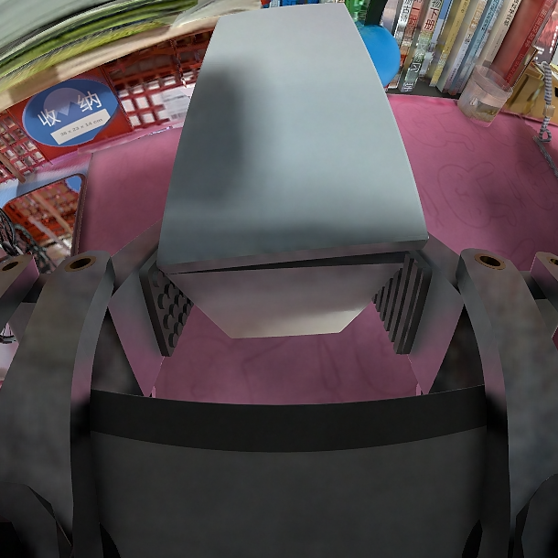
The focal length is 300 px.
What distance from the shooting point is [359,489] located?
0.059 ft

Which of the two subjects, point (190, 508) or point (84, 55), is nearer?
point (190, 508)

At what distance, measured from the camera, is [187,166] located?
6.0 centimetres

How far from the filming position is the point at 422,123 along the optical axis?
0.278m

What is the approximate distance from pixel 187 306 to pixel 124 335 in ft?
0.088

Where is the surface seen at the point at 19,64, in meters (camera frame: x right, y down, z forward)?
(-0.173, -0.141, 0.109)

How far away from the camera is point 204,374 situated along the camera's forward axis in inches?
7.29

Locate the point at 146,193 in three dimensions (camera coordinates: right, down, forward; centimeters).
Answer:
(-11.3, -7.3, 23.4)

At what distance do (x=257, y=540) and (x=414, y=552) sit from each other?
1.1cm

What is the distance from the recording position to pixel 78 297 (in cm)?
3.3

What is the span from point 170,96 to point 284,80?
214mm

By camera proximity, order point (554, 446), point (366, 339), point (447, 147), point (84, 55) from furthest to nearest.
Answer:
point (447, 147)
point (366, 339)
point (84, 55)
point (554, 446)

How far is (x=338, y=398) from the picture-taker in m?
0.182

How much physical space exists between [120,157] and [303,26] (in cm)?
24.0

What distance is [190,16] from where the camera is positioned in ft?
0.361

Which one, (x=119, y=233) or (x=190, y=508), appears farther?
(x=119, y=233)

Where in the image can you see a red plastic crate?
(86, 112)

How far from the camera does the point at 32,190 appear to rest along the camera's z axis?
22.6 cm

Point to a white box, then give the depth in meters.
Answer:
(275, 178), 0.056 meters
